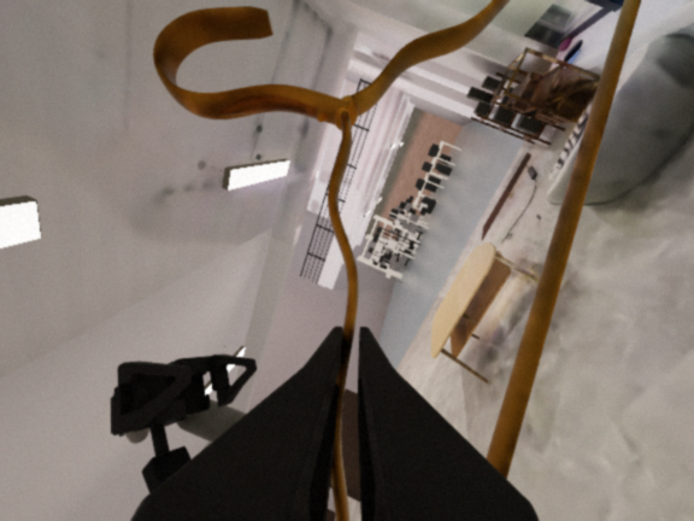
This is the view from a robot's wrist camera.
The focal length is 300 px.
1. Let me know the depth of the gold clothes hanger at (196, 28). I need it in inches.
5.6 in
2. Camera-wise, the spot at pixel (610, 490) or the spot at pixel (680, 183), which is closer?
the spot at pixel (610, 490)
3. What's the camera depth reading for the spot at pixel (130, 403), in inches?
12.6 in
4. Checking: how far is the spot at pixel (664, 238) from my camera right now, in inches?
48.0 in
